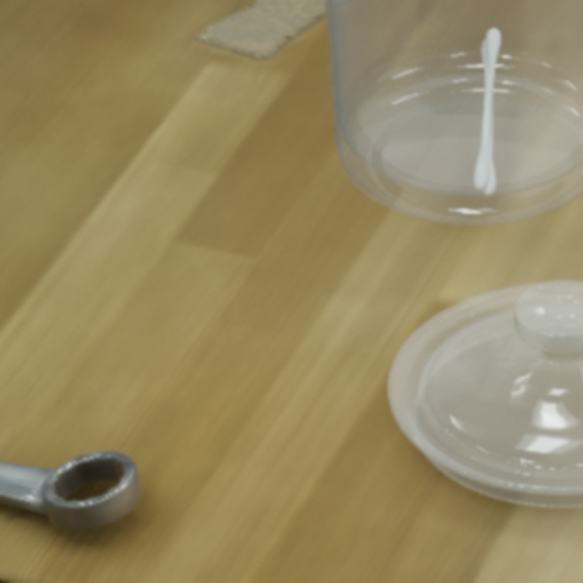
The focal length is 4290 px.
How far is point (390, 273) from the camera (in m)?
1.204
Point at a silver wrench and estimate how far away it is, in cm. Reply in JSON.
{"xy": [35, 485], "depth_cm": 111.4}
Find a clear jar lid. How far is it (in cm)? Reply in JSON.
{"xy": [547, 370], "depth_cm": 113.0}
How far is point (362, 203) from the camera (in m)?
1.233
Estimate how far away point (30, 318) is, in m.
1.188
